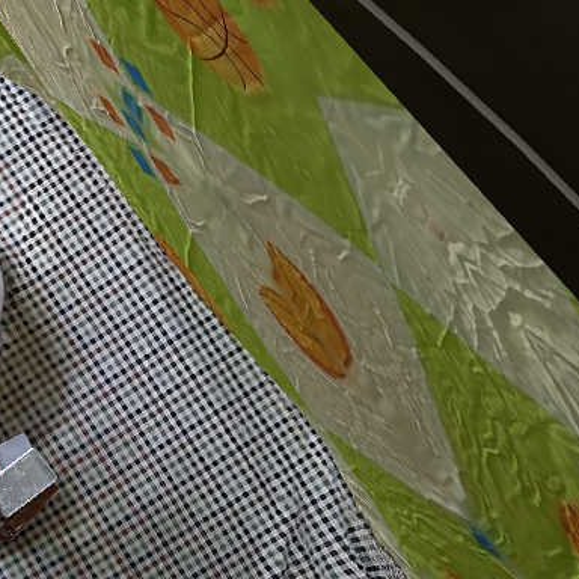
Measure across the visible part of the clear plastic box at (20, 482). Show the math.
Real size ~ 5.5 cm
Opposite edges: (7, 465), (32, 498)
Size in the image = sqrt((32 - 7)**2 + (498 - 465)**2) = 41 px
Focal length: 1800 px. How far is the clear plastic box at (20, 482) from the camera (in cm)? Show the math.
Depth = focal length * real size / size in the image = 1800 * 5.5 / 41 = 241.5 cm
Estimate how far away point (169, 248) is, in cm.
229.2
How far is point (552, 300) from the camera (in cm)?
120.6
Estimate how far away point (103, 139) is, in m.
2.145
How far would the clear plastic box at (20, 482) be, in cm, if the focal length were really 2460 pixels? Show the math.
Depth = focal length * real size / size in the image = 2460 * 5.5 / 41 = 330.0 cm
